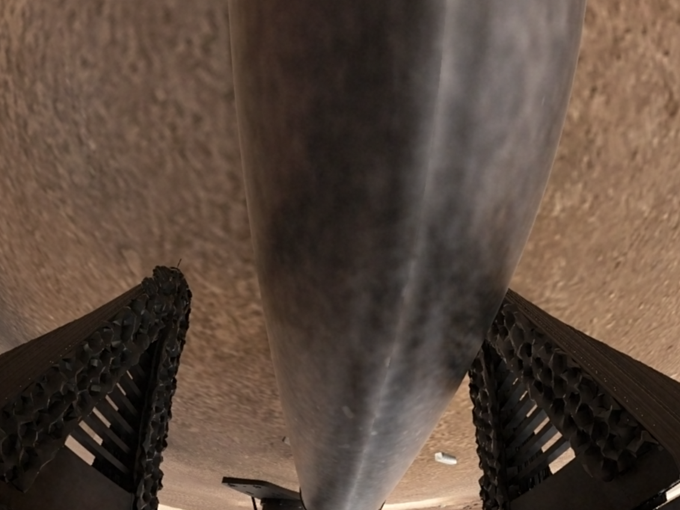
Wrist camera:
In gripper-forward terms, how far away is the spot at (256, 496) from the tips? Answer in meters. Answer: 0.040 meters
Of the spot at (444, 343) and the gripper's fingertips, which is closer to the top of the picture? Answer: the gripper's fingertips
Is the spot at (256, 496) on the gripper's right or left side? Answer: left
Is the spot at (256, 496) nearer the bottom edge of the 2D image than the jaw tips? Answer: yes
